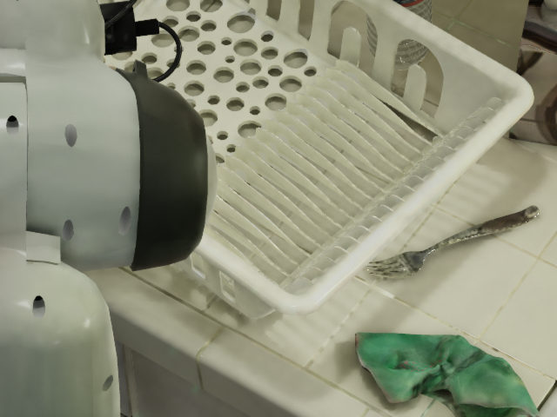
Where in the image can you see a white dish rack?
(466,134)

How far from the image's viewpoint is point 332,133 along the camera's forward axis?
1929 millimetres

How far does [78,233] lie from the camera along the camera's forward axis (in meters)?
1.11

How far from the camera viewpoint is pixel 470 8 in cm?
207.7

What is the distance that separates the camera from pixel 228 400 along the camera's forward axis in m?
1.83

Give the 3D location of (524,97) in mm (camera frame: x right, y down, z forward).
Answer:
(225, -101, 1846)

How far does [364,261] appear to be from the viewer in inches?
68.25

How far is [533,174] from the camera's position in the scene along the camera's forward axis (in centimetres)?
193.7

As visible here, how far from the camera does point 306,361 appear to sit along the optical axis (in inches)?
70.97

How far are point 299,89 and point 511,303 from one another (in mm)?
318

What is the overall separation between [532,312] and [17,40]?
0.80 metres

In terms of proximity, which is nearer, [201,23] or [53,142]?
[53,142]

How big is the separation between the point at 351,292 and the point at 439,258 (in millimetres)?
91

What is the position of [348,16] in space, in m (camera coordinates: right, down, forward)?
(0.072, -0.197, 2.071)

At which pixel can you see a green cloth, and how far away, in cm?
[486, 392], 172.9 cm

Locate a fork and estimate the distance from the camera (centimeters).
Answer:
(412,258), 186.9 centimeters

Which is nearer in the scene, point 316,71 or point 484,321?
point 484,321

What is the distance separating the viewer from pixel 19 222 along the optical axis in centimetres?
109.9

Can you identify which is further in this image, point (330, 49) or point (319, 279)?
point (330, 49)

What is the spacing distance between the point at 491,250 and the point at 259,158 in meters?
0.23
